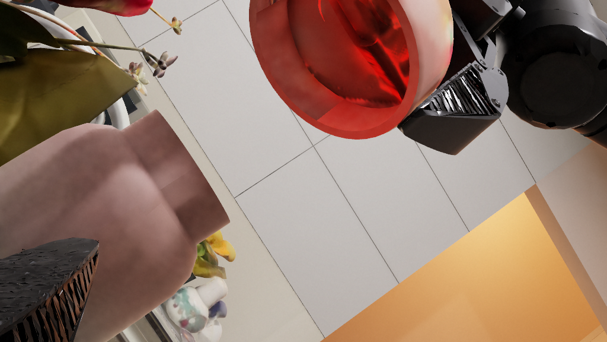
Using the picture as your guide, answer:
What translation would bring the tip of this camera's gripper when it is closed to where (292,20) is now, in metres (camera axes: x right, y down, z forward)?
(0.053, -0.038, 0.092)

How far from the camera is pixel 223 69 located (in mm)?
2152

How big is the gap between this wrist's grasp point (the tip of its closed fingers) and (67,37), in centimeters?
88.7

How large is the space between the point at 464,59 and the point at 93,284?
0.21 m

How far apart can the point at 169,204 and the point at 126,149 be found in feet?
0.11

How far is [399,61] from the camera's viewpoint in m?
0.28

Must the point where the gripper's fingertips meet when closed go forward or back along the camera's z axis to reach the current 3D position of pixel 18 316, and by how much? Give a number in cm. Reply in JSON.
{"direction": "back", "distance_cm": 6.7}

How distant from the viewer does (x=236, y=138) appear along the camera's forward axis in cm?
216.2

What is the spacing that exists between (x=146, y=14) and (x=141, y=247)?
1920 millimetres

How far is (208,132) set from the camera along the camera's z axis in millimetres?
2141

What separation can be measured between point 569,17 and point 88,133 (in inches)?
12.60

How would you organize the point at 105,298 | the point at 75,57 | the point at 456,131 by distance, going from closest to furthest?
the point at 456,131 → the point at 105,298 → the point at 75,57

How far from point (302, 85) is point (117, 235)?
0.348 feet

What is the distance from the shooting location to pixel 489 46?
14.18 inches

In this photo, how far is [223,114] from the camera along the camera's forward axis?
215.2cm

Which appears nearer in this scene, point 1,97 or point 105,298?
point 105,298

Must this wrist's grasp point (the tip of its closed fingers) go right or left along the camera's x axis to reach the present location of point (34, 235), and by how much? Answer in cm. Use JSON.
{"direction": "left", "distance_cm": 6.0}

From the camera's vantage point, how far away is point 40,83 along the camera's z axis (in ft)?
1.21

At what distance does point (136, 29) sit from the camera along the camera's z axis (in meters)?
2.09

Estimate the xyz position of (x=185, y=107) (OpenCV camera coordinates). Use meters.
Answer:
(-0.380, -0.206, 2.124)

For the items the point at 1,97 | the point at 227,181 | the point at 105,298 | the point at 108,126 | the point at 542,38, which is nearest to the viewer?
the point at 105,298

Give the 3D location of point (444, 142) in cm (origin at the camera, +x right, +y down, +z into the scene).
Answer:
(6.0, -1.2, 28.0)

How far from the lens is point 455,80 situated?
0.28 metres

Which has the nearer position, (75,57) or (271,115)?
(75,57)

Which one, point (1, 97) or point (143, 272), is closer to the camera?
point (143, 272)

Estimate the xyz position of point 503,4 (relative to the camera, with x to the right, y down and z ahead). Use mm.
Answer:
(110, -92, 362)
